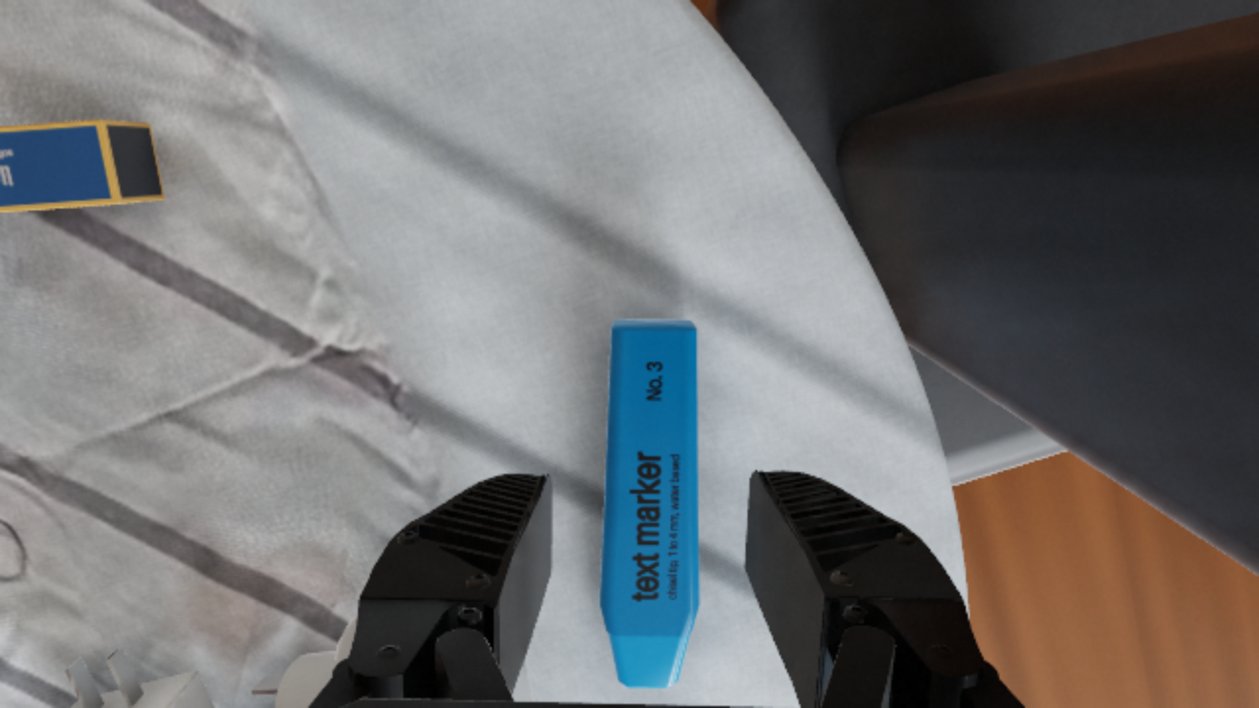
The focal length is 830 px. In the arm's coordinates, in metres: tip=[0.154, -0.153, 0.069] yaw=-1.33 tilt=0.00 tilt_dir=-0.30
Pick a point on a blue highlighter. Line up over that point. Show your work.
Blue highlighter: pixel (650, 567)
Where the gripper would land: (648, 494)
Gap right in the picture: about 0.000 m
Gap up in the picture: about -0.020 m
Picture right, in the arm's axes = (cos(yaw), sin(yaw)) = (cos(-1.33), sin(-1.33)) = (0.238, -0.971)
Picture up, in the arm's axes = (-sin(yaw), cos(yaw)) = (0.971, 0.238)
Move = gap right * picture right + gap up * picture up = 0.000 * (0.238, -0.971) + (-0.020) * (0.971, 0.238) = (-0.019, -0.005) m
Target = tip + move = (0.154, -0.153) + (-0.019, -0.005) = (0.135, -0.158) m
Distance to move = sqrt((-0.019)^2 + (-0.005)^2) = 0.01965 m
Lined up to begin with (within 0.02 m)? 0.01965 < 0.02, so yes
